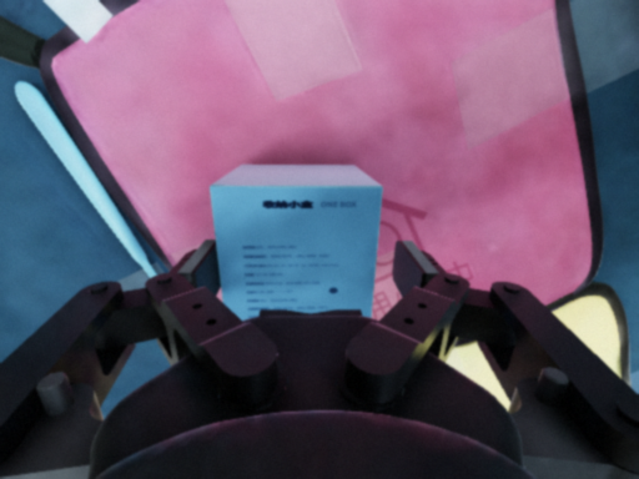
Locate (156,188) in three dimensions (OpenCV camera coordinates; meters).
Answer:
(-0.103, -0.032, 0.190)

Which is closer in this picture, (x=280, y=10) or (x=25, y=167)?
(x=280, y=10)

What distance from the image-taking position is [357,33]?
6.59 inches

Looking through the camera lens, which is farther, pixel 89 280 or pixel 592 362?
pixel 89 280

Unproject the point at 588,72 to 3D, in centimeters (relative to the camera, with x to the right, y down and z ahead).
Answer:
(16.4, -10.2, 18.5)

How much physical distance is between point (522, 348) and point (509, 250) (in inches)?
6.19

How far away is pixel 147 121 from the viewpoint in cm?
17.6

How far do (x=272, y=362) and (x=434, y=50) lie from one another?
0.615 ft

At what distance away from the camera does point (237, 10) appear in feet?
0.53

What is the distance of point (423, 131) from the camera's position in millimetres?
187

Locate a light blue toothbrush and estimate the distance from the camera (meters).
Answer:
(26, 95), 0.165 meters

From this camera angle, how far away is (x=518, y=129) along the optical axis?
0.19 metres

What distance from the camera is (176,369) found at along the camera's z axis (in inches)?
2.71

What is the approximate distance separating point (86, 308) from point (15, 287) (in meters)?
0.19

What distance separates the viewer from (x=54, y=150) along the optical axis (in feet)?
0.58

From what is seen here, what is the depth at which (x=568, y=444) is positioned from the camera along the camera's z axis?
0.06 meters

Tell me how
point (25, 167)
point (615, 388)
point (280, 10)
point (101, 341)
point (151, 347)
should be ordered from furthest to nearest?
point (151, 347) > point (25, 167) > point (280, 10) > point (101, 341) > point (615, 388)

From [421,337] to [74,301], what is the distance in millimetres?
100
